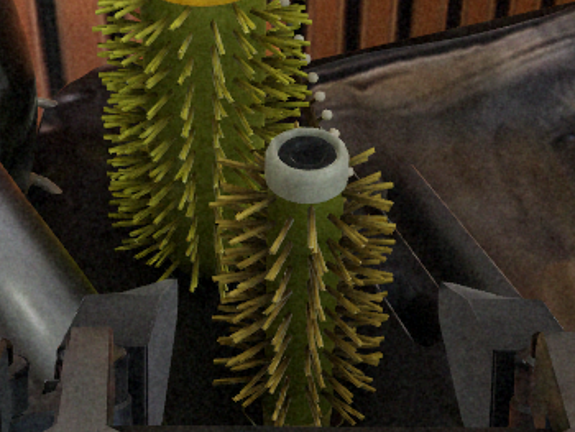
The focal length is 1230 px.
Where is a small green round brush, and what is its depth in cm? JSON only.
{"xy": [299, 261], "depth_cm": 26.8}
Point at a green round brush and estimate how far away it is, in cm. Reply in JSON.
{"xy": [206, 117], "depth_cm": 30.1}
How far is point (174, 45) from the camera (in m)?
0.290
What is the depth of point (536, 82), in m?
0.443
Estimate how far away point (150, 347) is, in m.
0.176
